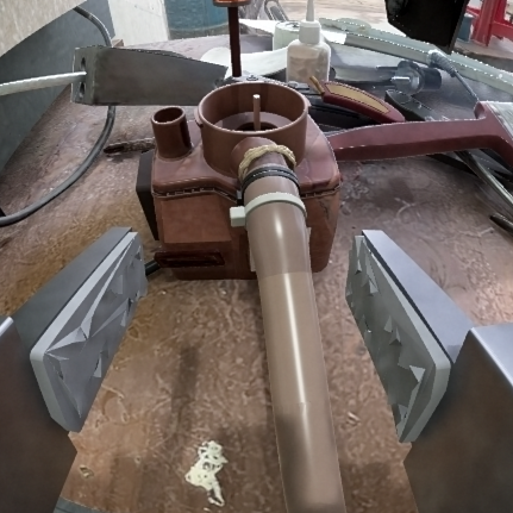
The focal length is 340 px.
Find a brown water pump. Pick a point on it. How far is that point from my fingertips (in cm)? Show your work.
Where the fingertips would meet: pixel (245, 266), depth ~ 7.0 cm
Brown water pump: pixel (171, 196), depth ~ 13.6 cm
Ahead = object depth - fingertip depth = 13.6 - 7.0 = 6.6 cm
Right of the fingertips ~ -3.1 cm
Down from the fingertips ~ -2.2 cm
Total distance = sqrt(ahead**2 + right**2 + down**2) = sqrt(6.6**2 + (-3.1)**2 + (-2.2)**2) = 7.6 cm
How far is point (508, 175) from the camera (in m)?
0.200
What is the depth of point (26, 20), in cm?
16.8
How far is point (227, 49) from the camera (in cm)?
35.3
